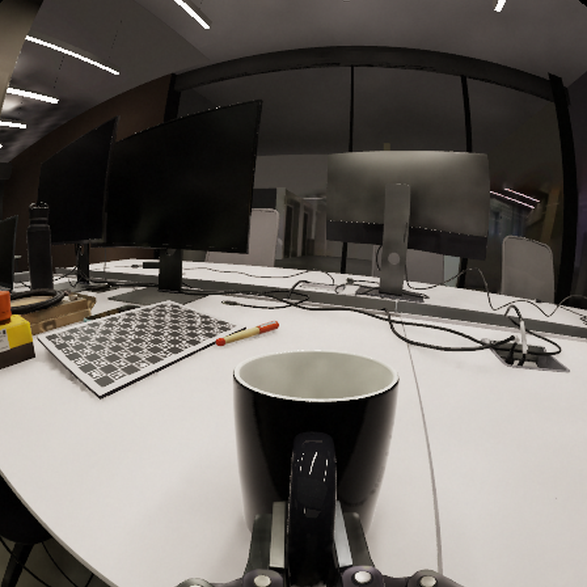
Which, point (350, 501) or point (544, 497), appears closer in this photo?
point (350, 501)

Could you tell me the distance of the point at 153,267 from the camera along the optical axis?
134.9cm

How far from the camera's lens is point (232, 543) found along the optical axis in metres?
0.121

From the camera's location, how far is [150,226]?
664 mm

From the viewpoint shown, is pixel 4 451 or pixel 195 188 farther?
pixel 195 188

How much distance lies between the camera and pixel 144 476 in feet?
0.530

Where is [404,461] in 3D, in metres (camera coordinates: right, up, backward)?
(0.091, -0.135, -0.197)

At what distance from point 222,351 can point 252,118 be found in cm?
47.2

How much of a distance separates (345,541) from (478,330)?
0.667 m

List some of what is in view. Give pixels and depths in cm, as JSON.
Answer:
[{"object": "checkered calibration board", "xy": [157, 338], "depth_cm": 39.9}, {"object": "black flask", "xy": [37, 249], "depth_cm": 55.2}, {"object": "screen", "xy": [83, 170], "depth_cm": 64.5}, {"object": "grey monitor", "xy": [447, 202], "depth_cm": 82.7}, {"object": "black cup", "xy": [319, 401], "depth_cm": 10.1}]

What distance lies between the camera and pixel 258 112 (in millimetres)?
529

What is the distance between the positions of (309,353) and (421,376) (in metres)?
0.251

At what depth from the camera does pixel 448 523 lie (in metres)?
0.129

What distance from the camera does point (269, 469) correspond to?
4.23 inches

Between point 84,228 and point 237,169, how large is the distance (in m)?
0.481

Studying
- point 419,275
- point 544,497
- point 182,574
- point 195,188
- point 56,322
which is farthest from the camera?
point 419,275

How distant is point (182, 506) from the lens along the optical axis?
0.143 metres

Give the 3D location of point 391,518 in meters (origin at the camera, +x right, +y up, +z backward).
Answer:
(0.064, -0.144, -0.142)
